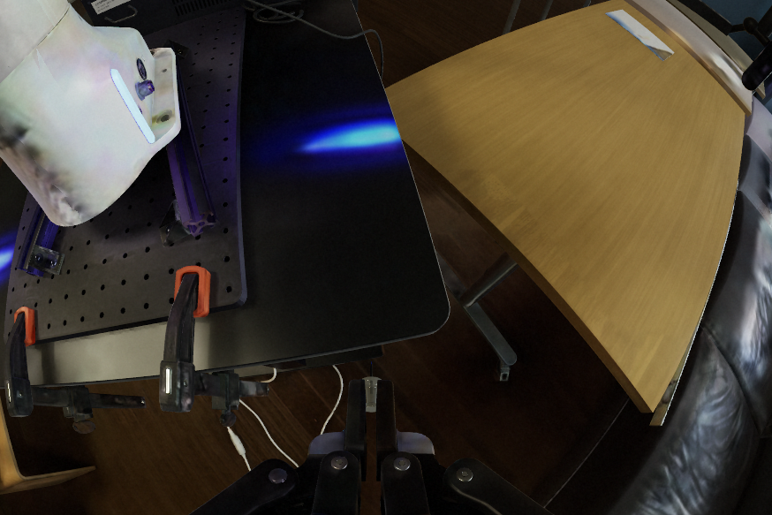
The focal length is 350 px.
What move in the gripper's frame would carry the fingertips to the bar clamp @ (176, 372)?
Left: 12.8 cm / down: 3.5 cm / forward: 4.8 cm.
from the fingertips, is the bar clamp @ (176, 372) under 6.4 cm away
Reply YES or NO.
NO.
